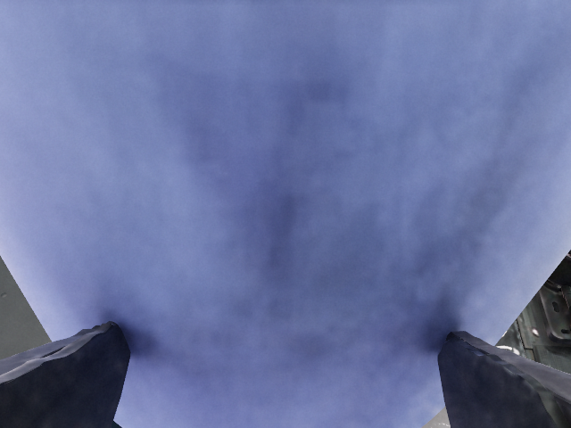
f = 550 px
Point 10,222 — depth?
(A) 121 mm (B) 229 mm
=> A
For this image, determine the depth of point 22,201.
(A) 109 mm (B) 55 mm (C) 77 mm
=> A
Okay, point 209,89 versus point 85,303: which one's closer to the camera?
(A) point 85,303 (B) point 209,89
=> B
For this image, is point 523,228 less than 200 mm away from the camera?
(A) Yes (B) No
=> A
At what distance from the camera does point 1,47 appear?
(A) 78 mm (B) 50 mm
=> A
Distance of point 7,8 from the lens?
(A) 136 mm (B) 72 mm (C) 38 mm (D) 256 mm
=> B
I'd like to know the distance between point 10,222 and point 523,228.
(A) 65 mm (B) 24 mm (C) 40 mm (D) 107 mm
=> D
